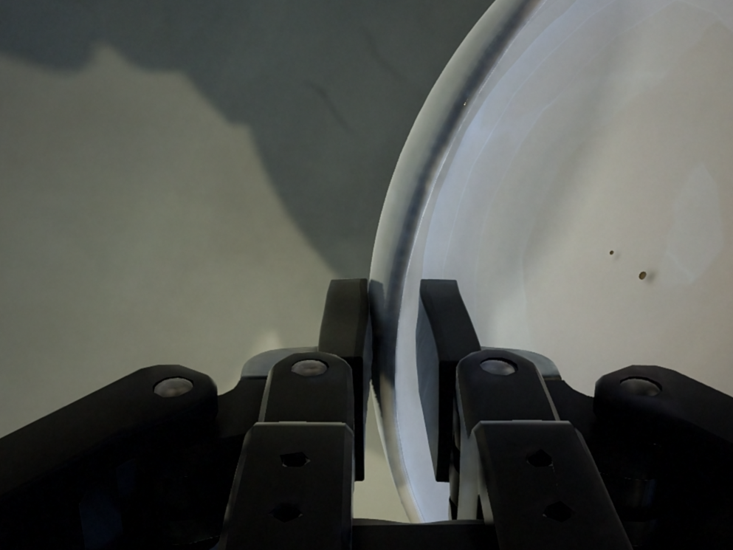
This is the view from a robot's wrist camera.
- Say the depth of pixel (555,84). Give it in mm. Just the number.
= 183
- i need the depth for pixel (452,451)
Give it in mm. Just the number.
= 125
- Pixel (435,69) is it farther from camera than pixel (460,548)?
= Yep
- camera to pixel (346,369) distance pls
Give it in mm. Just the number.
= 115
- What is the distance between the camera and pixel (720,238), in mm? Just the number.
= 219
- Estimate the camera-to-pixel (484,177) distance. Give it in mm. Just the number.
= 185
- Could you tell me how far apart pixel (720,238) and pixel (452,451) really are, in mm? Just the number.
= 129
